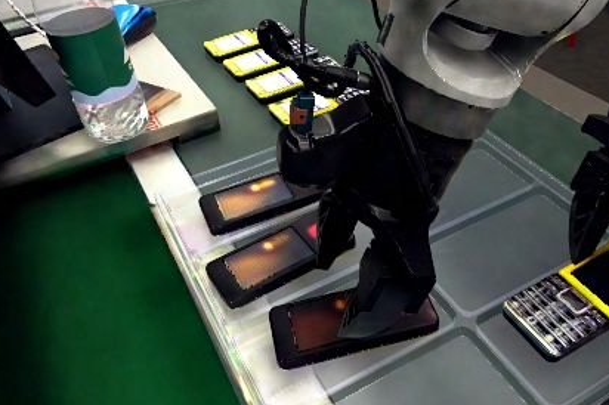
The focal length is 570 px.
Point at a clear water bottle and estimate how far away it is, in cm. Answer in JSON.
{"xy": [83, 18], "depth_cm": 52.4}
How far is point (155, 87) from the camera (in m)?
0.69
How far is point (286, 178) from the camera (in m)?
0.33
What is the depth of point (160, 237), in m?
0.56
